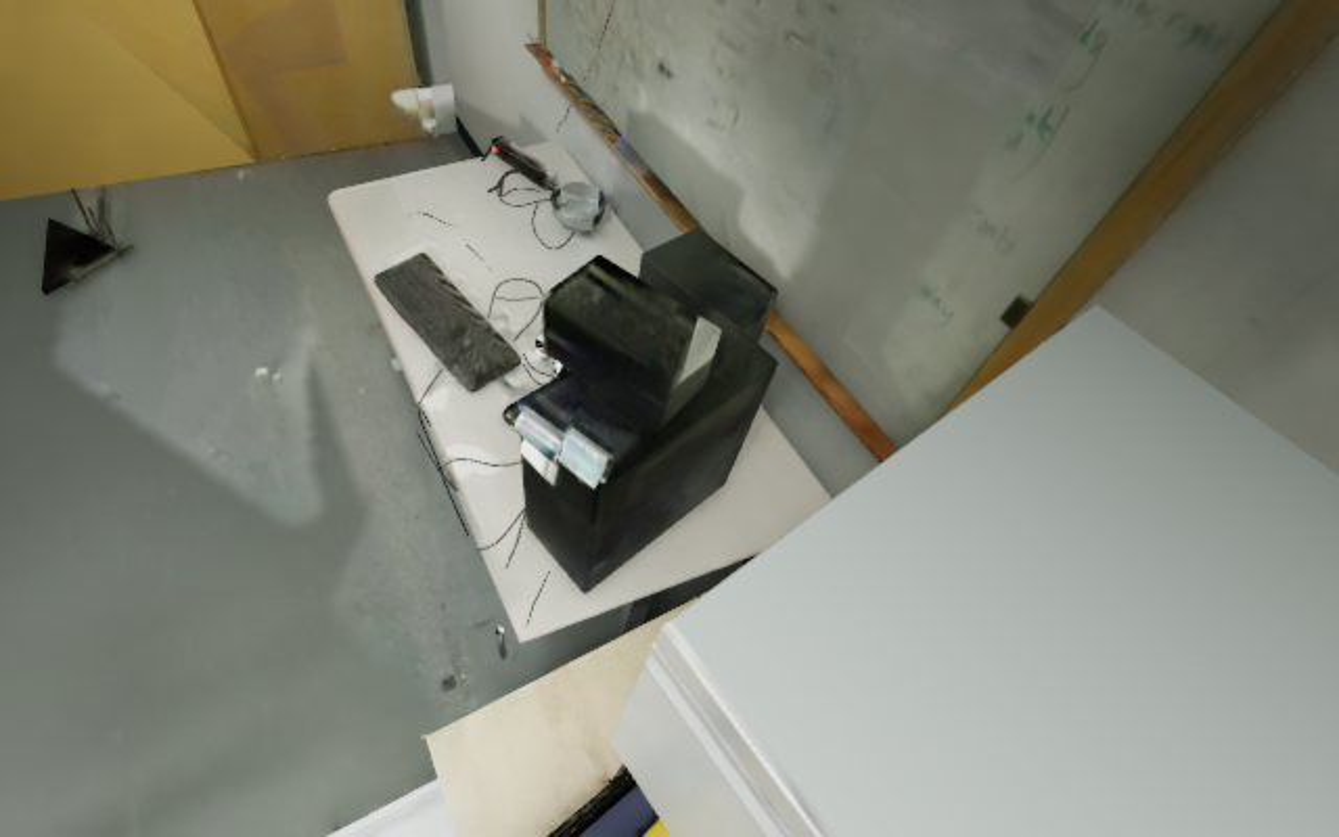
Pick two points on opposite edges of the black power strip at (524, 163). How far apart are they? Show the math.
Physical span: about 24.9 cm
Edge pixels: (491, 141), (558, 186)
Apparent span = sqrt((558 - 491)^2 + (186 - 141)^2) = 81 px
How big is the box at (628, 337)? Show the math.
Physical span: about 26.2 cm
Edge pixels: (553, 286), (700, 387)
Apparent span = sqrt((700 - 553)^2 + (387 - 286)^2) = 178 px
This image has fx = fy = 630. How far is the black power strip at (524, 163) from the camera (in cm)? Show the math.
Depth = focal length * physical span / apparent span = 630 * 24.9 / 81 = 193.7 cm
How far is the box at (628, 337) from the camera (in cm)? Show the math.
Depth = focal length * physical span / apparent span = 630 * 26.2 / 178 = 92.7 cm
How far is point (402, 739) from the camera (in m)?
1.62
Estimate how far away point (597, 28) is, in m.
1.69
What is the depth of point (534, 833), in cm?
81.7
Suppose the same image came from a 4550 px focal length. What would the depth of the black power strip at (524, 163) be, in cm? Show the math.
Depth = focal length * physical span / apparent span = 4550 * 24.9 / 81 = 1398.7 cm
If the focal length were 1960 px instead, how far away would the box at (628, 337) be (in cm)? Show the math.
Depth = focal length * physical span / apparent span = 1960 * 26.2 / 178 = 288.5 cm
